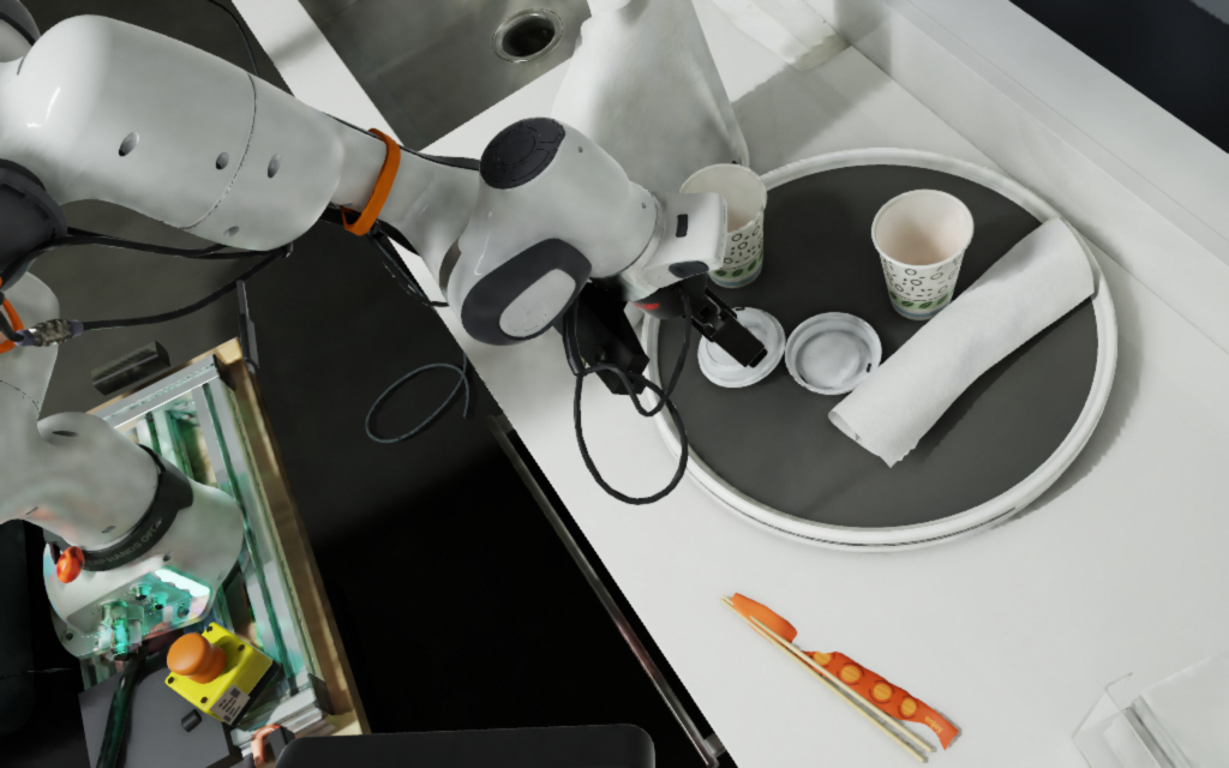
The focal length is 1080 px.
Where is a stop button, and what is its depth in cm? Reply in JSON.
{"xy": [220, 687], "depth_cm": 103.7}
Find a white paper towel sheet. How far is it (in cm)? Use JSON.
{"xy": [967, 352], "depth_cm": 98.9}
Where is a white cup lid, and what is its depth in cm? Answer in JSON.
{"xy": [844, 353], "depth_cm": 106.3}
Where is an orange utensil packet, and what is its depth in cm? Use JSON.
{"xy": [841, 665], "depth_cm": 93.6}
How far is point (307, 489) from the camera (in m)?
2.196
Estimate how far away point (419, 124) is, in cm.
163.4
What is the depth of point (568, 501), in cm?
107.8
